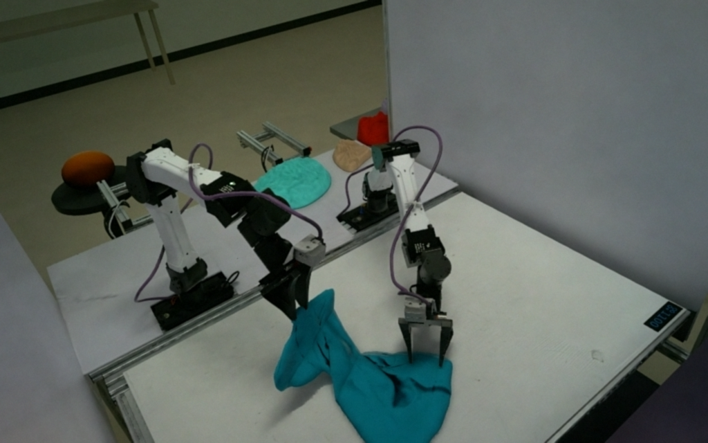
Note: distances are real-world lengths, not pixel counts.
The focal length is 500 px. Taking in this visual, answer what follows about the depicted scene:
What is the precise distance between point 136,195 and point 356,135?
113.8 cm

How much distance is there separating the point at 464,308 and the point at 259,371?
510 millimetres

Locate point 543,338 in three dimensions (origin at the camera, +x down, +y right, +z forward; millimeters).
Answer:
(264, 431, 1143)

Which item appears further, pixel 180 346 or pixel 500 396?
pixel 180 346

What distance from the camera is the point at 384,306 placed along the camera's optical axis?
1.267m

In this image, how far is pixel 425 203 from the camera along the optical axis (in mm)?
1658

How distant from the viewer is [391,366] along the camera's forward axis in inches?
43.67

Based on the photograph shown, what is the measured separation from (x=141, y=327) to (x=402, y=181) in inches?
29.53

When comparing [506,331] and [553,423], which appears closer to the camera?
[553,423]

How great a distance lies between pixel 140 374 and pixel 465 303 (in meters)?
0.788

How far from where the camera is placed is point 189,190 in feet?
3.191

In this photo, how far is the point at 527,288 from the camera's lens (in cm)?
127.4

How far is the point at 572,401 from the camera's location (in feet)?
3.313

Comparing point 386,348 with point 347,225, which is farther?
point 347,225

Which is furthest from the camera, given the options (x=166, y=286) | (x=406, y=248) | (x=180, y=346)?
(x=166, y=286)

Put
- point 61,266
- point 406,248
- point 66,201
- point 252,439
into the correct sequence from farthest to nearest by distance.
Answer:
1. point 66,201
2. point 61,266
3. point 406,248
4. point 252,439

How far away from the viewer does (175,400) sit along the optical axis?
3.588 ft

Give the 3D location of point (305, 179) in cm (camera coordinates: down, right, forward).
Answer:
(-14.2, -16.6, 171.4)

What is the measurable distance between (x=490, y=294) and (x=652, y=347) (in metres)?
0.364

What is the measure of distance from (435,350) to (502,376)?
0.505ft

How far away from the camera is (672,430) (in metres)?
0.958

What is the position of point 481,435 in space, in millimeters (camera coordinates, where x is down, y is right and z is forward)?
(410, 245, 968)

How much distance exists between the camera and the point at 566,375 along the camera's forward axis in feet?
3.473
